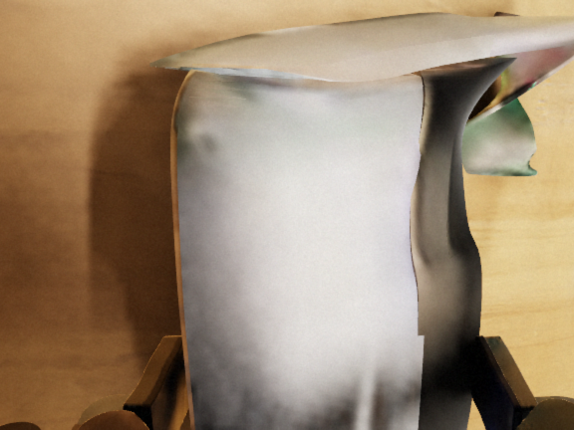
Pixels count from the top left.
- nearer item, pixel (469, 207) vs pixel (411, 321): pixel (411, 321)
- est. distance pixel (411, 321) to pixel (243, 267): 1.9 in
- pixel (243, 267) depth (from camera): 4.8 in
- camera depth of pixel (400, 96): 6.3 in
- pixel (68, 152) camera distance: 7.0 in
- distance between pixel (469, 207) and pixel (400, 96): 3.9 in
